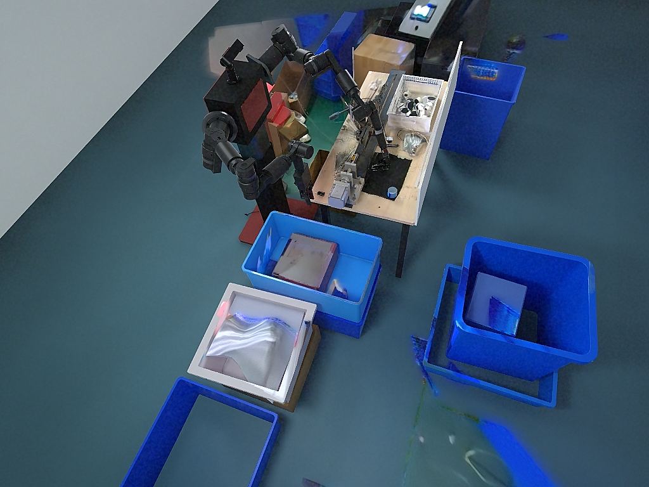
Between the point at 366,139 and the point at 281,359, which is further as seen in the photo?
the point at 366,139

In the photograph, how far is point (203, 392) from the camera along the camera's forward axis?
2.20 metres

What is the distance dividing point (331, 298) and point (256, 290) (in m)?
0.42

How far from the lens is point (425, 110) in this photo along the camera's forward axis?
2.43m

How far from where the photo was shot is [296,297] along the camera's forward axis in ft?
7.07

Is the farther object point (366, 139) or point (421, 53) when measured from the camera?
point (421, 53)

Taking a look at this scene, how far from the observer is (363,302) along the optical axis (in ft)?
6.76

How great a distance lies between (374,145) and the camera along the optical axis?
230.4 cm

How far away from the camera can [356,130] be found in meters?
2.18

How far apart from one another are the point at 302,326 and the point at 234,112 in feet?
3.60

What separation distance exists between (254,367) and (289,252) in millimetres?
675

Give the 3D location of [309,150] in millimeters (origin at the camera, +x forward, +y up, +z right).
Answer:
(1668, 397, -64)

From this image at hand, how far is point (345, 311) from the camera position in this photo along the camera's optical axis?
6.780 feet

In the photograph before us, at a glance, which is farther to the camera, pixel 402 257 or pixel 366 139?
pixel 402 257

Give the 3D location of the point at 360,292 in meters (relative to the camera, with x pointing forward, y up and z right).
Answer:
(2.251, -0.280, 0.207)

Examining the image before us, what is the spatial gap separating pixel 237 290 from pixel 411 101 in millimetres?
1571

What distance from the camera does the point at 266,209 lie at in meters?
2.67
